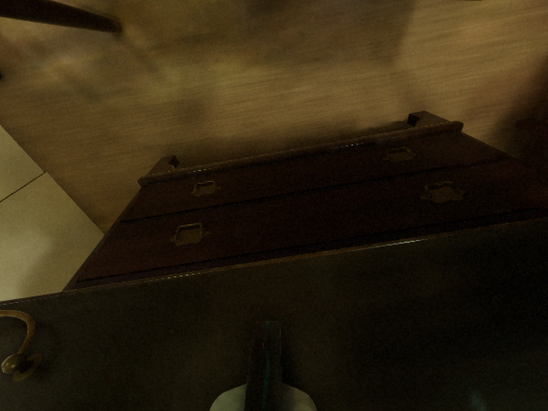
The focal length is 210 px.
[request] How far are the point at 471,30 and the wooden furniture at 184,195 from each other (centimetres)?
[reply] Around 97.3 cm.
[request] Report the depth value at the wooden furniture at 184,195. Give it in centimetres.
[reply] Around 58.4 cm.
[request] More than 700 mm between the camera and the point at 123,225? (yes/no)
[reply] No.
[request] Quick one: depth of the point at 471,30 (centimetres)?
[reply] Around 59.1 cm.
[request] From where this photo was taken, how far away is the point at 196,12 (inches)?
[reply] Around 21.4 in.
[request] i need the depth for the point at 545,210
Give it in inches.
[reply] Around 14.1 in.
